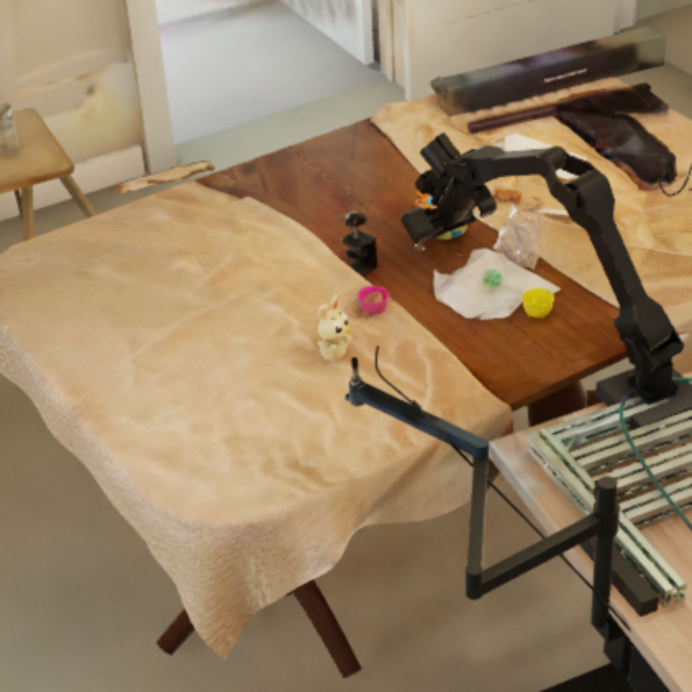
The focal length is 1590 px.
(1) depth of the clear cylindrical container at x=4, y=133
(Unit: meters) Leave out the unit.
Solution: 3.60
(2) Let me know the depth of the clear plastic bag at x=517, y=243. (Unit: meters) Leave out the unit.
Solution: 3.10
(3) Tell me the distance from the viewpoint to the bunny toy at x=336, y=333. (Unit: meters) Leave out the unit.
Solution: 2.82
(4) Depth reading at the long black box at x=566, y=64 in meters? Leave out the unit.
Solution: 3.60
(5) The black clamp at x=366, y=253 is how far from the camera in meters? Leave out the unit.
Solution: 3.08
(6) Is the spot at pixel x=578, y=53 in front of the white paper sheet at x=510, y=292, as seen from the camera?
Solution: no
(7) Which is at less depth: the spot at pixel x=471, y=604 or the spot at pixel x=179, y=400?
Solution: spot at pixel x=179, y=400
